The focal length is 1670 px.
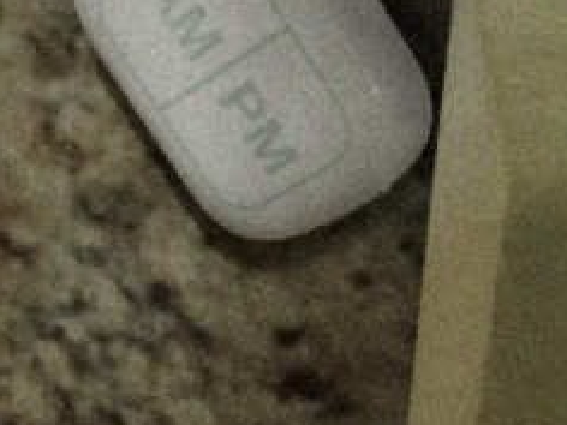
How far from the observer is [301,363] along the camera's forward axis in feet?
0.988

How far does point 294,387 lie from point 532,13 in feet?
0.511

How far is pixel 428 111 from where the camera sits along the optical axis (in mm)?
260

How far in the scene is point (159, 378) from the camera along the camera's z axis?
0.315 m

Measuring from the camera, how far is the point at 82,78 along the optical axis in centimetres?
29.7

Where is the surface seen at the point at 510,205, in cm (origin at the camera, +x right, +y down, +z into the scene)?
(1.6, -0.1, 12.1)

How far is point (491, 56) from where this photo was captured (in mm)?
147

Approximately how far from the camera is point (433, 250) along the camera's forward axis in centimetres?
18.3

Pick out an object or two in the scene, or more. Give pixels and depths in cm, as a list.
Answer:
- small white case (339, 121): 25.4 cm

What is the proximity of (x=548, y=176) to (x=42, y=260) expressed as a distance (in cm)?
20.5

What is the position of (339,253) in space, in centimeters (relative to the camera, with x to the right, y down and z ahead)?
(1.0, 0.7, 28.9)

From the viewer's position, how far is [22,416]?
0.333 m

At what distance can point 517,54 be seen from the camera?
14.7 cm
